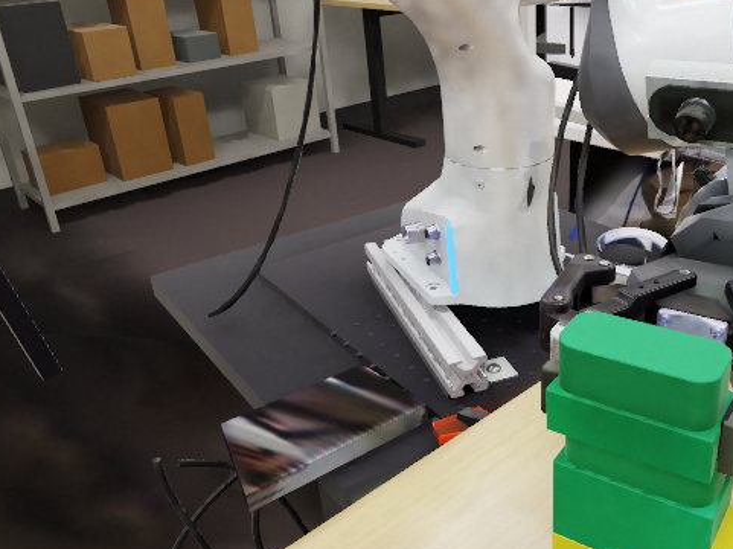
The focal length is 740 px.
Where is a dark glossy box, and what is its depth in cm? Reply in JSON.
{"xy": [253, 443], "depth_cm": 64.6}
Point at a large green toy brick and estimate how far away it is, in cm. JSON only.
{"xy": [646, 517], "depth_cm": 27.8}
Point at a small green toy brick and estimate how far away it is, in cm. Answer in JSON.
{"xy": [674, 430], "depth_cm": 25.5}
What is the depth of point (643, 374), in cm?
25.4
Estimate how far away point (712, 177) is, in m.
0.42
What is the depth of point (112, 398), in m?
1.97
